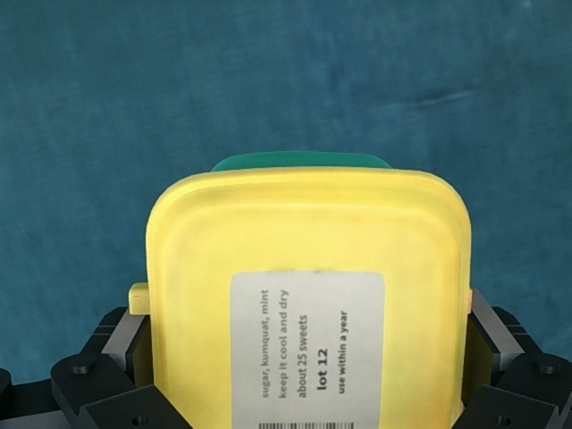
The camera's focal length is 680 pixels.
Question: Could you estimate how far the spot at 525,363 is from the camera? Answer in a sentence.
Answer: The estimated depth of the spot at 525,363 from the camera is 132 mm.

Question: Range to the spot at 170,421? Answer in a sentence.
Answer: The spot at 170,421 sits 105 mm from the camera.

Question: Guess how far the spot at 214,315 is from the lens. Answer in a sentence.
Answer: By my estimate, the spot at 214,315 is 145 mm from the camera.

Question: Let me check the distance from the spot at 266,238 to the spot at 525,363. Answer in a sentence.
Answer: The distance of the spot at 266,238 from the spot at 525,363 is about 57 mm.

Question: how far away is the spot at 384,285 from the spot at 214,315
Answer in a sentence.
Answer: Measured point to point, the spot at 214,315 and the spot at 384,285 are 37 mm apart.

Question: what depth is the spot at 330,423 at
Answer in a sentence.
Answer: The depth of the spot at 330,423 is 153 mm.

Question: Estimate the camera's range to the spot at 266,238. Answer in a sentence.
Answer: The depth of the spot at 266,238 is 141 mm.

Question: Range to the spot at 324,377? Answer in a sentence.
Answer: The spot at 324,377 appears at a camera distance of 150 mm.

